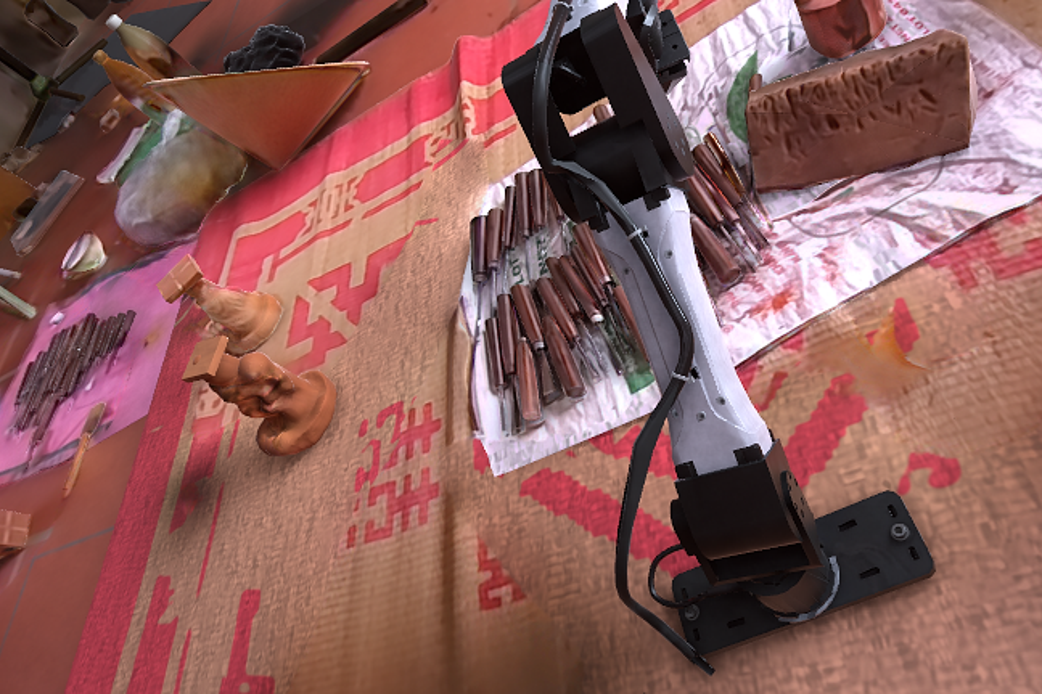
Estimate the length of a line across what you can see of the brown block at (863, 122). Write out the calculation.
Real size ≈ 12.0 cm
Opposite edges: (845, 59), (879, 173)
Size in the image = √((879 − 845)² + (173 − 59)²) = 119 px
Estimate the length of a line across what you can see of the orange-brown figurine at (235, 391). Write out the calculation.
Real size ≈ 19.3 cm
Opposite edges: (183, 372), (327, 425)
Size in the image = √((327 − 183)² + (425 − 372)²) = 153 px
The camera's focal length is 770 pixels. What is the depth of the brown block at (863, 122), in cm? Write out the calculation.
Depth = focal length × real size ÷ size in the image = 770 × 12.0 ÷ 119 = 77.6 cm
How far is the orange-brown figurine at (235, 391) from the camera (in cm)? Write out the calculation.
Depth = focal length × real size ÷ size in the image = 770 × 19.3 ÷ 153 = 97.1 cm
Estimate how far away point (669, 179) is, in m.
0.522
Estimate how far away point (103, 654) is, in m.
1.067
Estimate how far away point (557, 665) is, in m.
0.690
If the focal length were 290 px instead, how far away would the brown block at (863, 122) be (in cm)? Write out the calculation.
Depth = focal length × real size ÷ size in the image = 290 × 12.0 ÷ 119 = 29.2 cm
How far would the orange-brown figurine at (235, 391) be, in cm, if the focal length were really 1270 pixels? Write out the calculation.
Depth = focal length × real size ÷ size in the image = 1270 × 19.3 ÷ 153 = 160.2 cm
